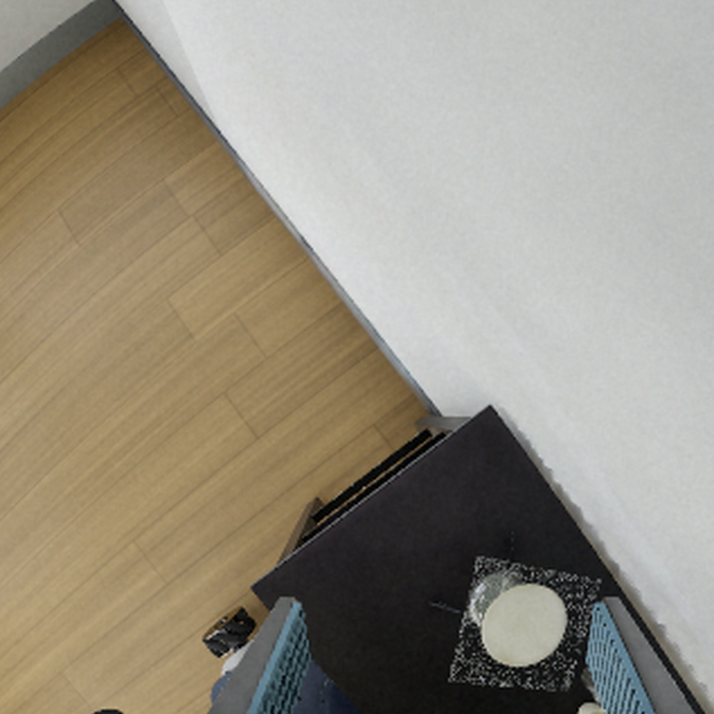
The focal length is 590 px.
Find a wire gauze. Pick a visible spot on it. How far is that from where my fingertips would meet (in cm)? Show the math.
Where the fingertips would meet: pixel (449, 610), depth ≈ 18.2 cm
Wire gauze: pixel (534, 629), depth ≈ 64.2 cm
Forward = object depth - fingertip depth = 64.2 - 18.2 = 46.0 cm
Right of the fingertips ≈ 10.3 cm
Down from the fingertips ≈ 16.3 cm
Distance = sqrt(forward^2 + right^2 + down^2) = sqrt(46.0^2 + 10.3^2 + 16.3^2) = 49.9 cm
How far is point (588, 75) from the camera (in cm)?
20.5
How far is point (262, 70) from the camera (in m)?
0.589
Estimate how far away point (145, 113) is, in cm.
134.7
